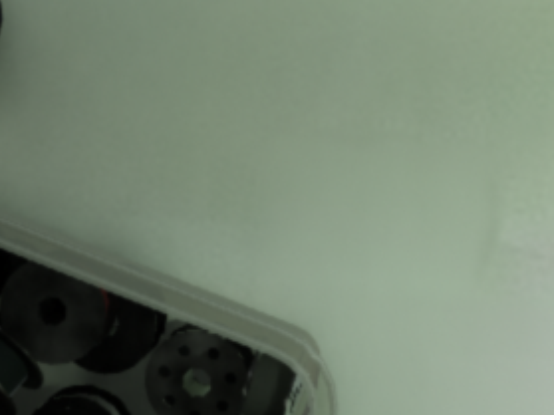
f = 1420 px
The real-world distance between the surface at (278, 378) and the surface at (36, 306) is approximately 48 millimetres.
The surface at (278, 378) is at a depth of 272 millimetres.
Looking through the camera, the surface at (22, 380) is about 282 millimetres away.
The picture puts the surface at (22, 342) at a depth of 277 millimetres.
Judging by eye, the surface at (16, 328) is 277 millimetres from the camera.
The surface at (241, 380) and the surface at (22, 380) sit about 43 millimetres from each other.
